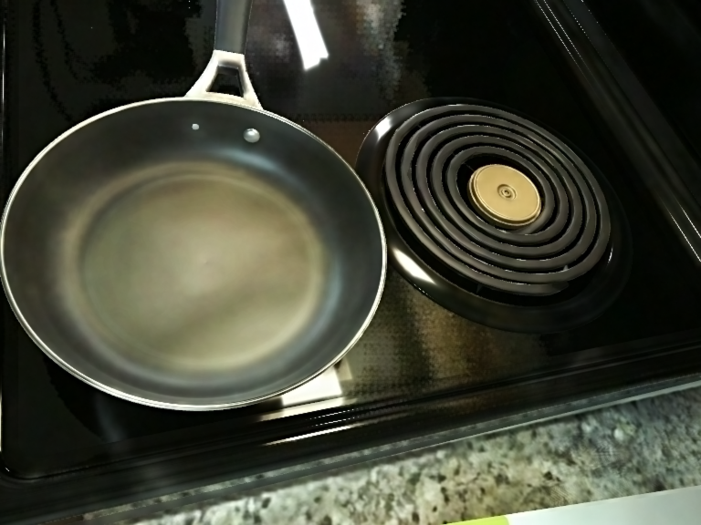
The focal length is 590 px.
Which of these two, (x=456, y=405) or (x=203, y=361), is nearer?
(x=203, y=361)

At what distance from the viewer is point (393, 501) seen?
393mm

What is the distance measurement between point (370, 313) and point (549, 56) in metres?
0.420

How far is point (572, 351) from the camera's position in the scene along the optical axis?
1.395ft

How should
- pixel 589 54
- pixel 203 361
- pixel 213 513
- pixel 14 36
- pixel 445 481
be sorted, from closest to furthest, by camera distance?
pixel 203 361 → pixel 213 513 → pixel 445 481 → pixel 14 36 → pixel 589 54

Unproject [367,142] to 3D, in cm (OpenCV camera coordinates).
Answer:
(1.4, -9.9, 48.3)

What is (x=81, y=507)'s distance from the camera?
0.975ft

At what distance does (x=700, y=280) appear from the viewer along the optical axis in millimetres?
493

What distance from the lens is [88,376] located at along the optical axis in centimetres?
28.3

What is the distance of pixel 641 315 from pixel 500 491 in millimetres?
176

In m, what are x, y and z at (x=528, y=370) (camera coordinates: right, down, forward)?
(0.123, 0.075, 0.408)

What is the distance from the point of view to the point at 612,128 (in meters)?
0.573

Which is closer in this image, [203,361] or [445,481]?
[203,361]

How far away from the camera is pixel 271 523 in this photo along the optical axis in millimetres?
369

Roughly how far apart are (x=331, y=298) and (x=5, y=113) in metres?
0.270

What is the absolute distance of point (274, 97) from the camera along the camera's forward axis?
19.30 inches

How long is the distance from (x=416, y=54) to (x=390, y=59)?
0.031 metres
